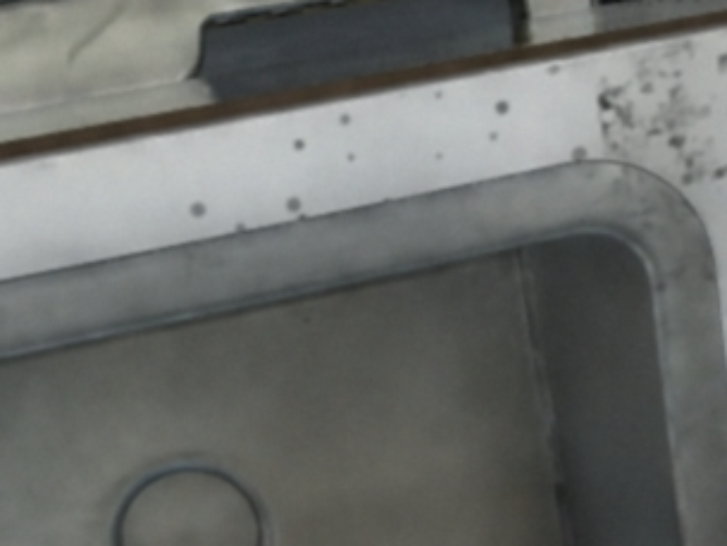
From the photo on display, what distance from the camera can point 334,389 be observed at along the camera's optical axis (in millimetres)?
322

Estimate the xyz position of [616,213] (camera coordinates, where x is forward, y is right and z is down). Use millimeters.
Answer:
(249, 52, -12)

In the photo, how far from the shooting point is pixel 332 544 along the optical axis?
332mm

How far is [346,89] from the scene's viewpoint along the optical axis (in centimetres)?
24.8

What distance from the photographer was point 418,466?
330 millimetres

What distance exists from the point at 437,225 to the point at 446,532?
0.122 m

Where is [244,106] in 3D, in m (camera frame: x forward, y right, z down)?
(0.246, -0.024, -0.034)

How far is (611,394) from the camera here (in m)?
0.289

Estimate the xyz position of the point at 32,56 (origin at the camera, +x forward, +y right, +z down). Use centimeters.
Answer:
(35.3, -9.5, -6.2)

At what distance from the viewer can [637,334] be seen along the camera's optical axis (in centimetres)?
26.7

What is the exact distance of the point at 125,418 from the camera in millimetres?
316

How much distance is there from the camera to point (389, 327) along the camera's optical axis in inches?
12.59

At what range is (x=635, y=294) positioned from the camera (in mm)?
263
